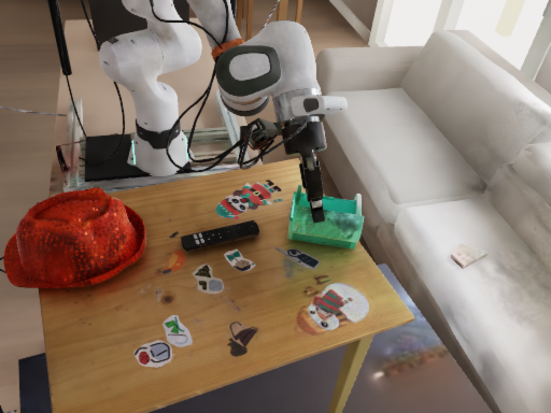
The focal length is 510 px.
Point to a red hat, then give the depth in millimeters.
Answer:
[86, 246], 877 millimeters

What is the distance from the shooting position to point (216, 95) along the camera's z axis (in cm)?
175.8

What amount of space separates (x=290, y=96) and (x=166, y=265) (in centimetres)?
38.5

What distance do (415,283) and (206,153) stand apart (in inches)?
37.69

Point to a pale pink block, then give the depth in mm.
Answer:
(471, 257), 1745 mm

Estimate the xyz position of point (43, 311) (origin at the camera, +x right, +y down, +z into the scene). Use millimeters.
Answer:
(-389, 176, 849)

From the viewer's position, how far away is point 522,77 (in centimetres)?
237.5

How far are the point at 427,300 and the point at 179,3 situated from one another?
1.437m

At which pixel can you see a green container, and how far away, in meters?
[344, 226], 0.901 meters

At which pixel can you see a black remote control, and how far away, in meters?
(215, 236), 0.993 meters

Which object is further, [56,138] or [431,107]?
[431,107]

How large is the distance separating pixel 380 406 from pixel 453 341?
508 millimetres

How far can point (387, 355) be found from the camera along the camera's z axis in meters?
1.444

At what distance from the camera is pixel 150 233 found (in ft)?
3.292

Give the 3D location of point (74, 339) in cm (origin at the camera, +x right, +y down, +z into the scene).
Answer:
(-32.4, 21.4, 81.5)

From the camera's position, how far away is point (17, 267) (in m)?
0.914

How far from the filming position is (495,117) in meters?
2.103

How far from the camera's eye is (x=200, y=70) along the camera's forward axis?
195.5 centimetres

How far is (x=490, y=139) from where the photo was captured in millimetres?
2109

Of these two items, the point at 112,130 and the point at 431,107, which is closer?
the point at 112,130

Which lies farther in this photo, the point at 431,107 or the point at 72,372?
the point at 431,107
